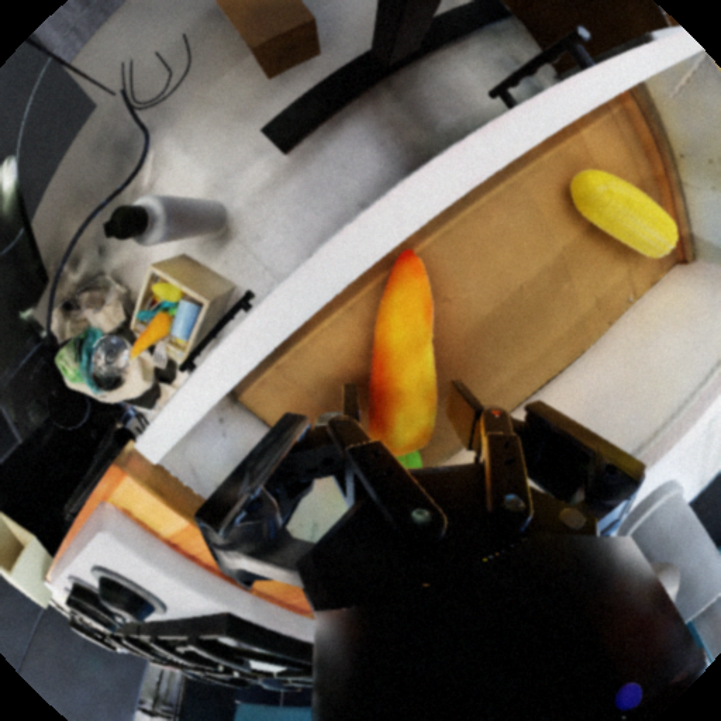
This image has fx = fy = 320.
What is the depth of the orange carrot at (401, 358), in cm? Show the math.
True span ≈ 3.1 cm
Edges: (371, 358), (434, 359)
Span in pixels = √((434 − 371)² + (359 − 358)²) = 63 px
Depth = focal length × true span ÷ span in pixels = 320 × 3.1 ÷ 63 = 15.7 cm
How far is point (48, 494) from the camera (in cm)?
41.4
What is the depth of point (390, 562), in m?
0.06
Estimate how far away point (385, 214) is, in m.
0.07
